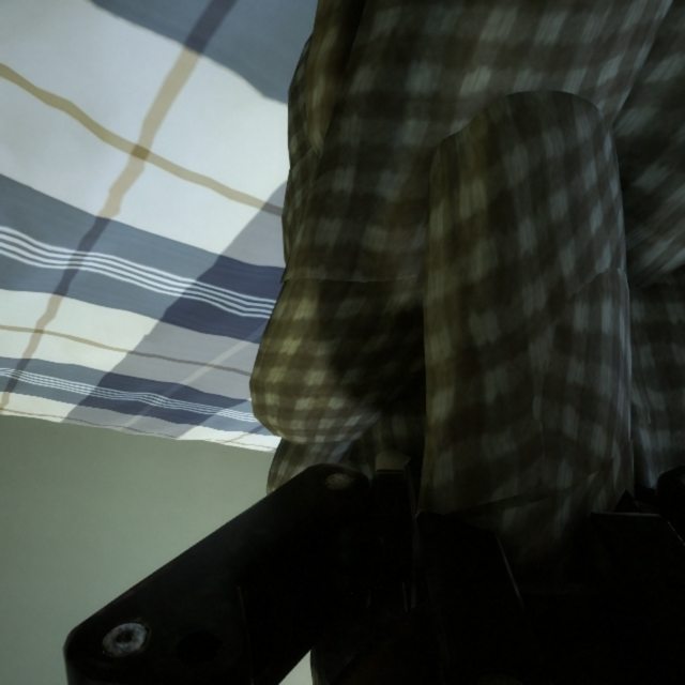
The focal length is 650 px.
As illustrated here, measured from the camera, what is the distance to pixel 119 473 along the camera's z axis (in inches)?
75.85

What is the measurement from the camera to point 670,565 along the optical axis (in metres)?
0.09

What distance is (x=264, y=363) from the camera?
13.2cm

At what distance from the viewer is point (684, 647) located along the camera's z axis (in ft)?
0.24

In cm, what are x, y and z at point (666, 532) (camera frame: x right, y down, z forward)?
(4.7, 2.8, 9.5)

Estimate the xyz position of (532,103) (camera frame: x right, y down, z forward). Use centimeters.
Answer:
(2.9, -3.7, 10.0)

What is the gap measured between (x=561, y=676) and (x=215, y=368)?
63.3 cm

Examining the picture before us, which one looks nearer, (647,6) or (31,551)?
(647,6)

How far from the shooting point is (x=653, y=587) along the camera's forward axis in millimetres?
84

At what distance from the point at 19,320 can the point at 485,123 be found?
22.94 inches

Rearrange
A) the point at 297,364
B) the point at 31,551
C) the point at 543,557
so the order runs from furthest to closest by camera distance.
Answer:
the point at 31,551
the point at 297,364
the point at 543,557

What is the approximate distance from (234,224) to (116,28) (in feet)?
0.49

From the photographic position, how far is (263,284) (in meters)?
0.50

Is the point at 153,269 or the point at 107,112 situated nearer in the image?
the point at 107,112

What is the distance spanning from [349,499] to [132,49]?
257 mm

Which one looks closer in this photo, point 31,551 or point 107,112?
point 107,112

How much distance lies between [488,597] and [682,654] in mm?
22

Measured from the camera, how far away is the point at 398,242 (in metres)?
0.11

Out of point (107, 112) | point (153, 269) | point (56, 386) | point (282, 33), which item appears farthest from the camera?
point (56, 386)

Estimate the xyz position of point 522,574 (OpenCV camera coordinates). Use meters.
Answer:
(0.026, 0.034, 0.096)

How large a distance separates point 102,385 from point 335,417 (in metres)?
0.69

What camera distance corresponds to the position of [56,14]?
279 mm

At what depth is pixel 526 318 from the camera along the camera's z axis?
0.10 meters
